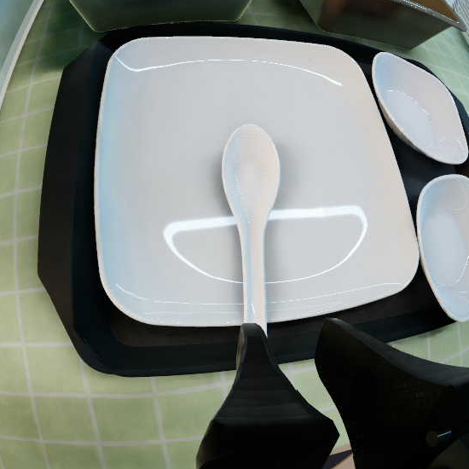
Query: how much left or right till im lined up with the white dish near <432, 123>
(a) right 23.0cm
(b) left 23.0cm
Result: a
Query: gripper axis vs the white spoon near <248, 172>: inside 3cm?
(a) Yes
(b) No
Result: b
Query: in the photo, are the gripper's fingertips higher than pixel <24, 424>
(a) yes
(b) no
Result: a
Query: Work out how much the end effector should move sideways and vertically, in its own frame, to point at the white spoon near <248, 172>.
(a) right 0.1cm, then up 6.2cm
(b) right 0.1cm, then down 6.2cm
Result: a
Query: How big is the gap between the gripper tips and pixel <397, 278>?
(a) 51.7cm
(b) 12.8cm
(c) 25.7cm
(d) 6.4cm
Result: b
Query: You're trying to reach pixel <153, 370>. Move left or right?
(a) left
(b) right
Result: a
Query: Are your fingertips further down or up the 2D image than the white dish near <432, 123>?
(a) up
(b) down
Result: b
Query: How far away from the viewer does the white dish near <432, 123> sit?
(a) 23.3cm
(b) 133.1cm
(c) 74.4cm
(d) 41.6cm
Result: a
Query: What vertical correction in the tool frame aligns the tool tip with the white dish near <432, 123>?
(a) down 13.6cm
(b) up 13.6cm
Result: b
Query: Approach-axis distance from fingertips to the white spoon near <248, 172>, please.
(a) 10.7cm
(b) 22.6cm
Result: a
